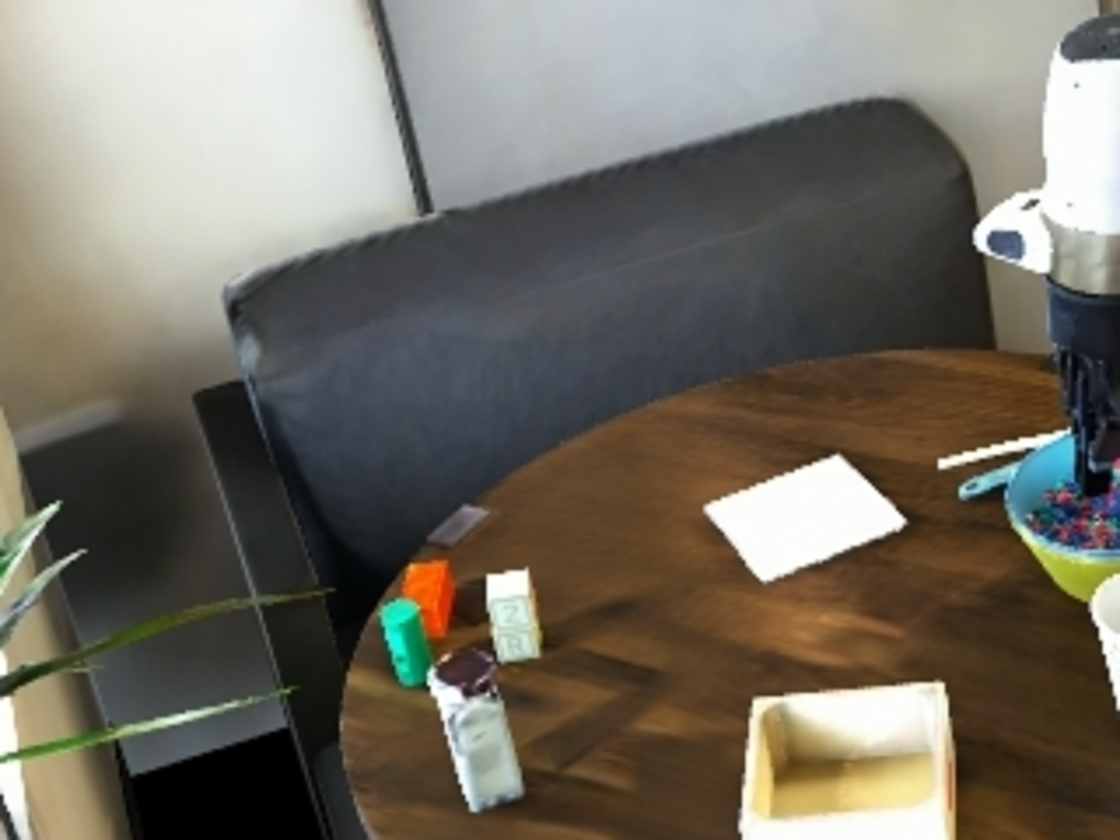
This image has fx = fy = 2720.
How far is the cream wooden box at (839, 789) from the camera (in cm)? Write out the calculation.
True size ≈ 13.9 cm
Edge pixels: (742, 798), (954, 780)
Size in the image = sqrt((954 - 742)^2 + (798 - 780)^2) = 213 px
Distance from the camera = focal length * true size / size in the image = 2720 * 13.9 / 213 = 177.5 cm
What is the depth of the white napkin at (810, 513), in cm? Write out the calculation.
True size ≈ 12.4 cm
Edge pixels: (731, 545), (874, 489)
Size in the image = sqrt((874 - 731)^2 + (545 - 489)^2) = 154 px
Distance from the camera = focal length * true size / size in the image = 2720 * 12.4 / 154 = 219.0 cm
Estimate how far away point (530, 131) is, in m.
3.438
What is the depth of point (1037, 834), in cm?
178.7
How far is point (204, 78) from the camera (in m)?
3.270
